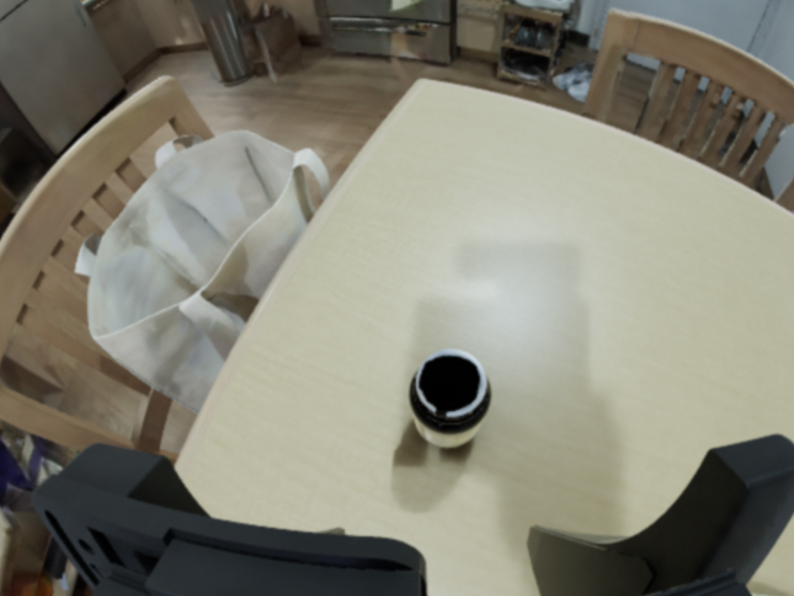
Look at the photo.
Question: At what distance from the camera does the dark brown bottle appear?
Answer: 276 mm.

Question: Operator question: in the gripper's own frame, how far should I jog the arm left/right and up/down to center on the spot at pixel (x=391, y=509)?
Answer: Left 29 mm, then down 74 mm.

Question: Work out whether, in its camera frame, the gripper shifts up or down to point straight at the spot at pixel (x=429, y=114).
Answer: Up.

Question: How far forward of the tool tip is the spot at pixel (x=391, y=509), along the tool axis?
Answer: 89 mm.

